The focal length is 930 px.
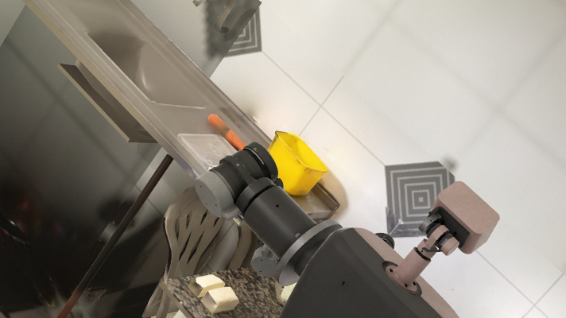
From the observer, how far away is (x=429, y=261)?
1687 millimetres

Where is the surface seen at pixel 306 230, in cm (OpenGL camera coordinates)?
(4.5, -13.5, -176.1)

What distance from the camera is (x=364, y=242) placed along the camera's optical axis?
1739 mm

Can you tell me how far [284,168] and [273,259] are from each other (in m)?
0.75

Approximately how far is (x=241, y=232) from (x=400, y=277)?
1321 mm

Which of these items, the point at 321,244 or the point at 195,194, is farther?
the point at 195,194

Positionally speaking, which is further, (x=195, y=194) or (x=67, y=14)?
(x=67, y=14)

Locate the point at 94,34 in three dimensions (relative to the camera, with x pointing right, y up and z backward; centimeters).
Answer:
(-59.5, 39.2, -290.6)

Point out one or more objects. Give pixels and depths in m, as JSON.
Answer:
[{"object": "pale cheese block", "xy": [215, 304], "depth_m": 2.293}]

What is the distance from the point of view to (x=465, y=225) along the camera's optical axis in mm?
1663

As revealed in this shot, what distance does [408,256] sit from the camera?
1693 millimetres

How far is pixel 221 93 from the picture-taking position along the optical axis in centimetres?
307.4

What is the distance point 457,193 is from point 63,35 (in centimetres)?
149.5

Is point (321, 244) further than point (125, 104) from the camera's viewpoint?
No

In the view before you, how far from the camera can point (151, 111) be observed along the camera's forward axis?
2.65m

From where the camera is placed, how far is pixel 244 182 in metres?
1.85

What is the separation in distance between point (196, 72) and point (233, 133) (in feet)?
1.29

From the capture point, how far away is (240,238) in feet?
9.72
